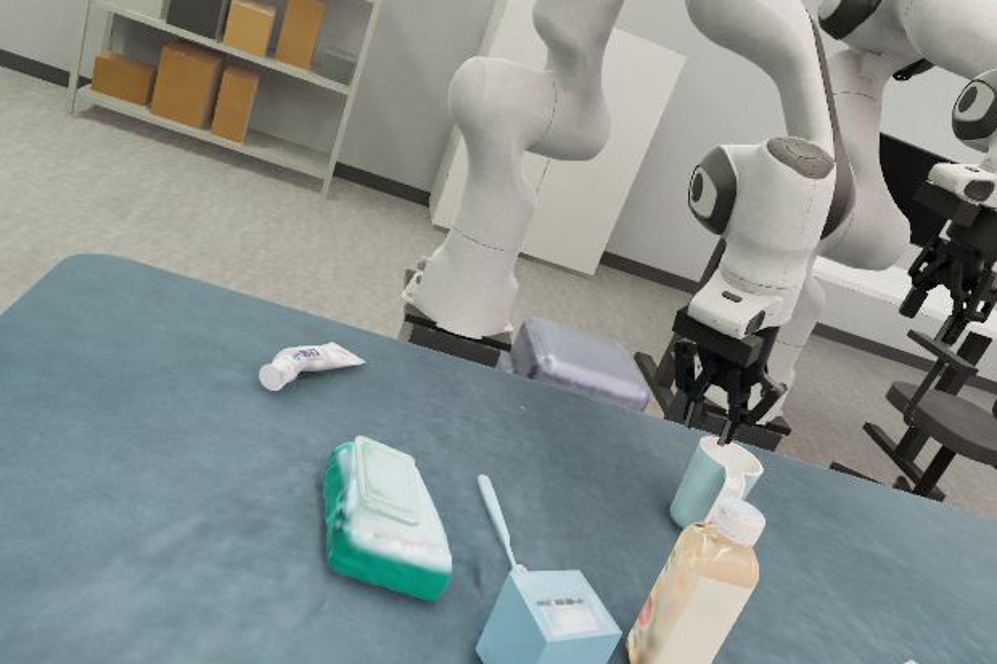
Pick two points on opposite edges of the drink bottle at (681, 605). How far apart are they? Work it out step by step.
Real size ≈ 7.4 cm
Opposite edges: (652, 590), (730, 630)
Size in pixels = √((730 − 652)² + (630 − 590)²) = 88 px
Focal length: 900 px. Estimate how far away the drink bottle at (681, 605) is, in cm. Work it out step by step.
Depth = focal length × real size / size in pixels = 900 × 7.4 / 88 = 75.7 cm
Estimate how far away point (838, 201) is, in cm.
96.7
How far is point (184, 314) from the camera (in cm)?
110.7
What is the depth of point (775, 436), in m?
1.49
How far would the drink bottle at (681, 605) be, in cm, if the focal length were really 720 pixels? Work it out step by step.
Depth = focal length × real size / size in pixels = 720 × 7.4 / 88 = 60.5 cm
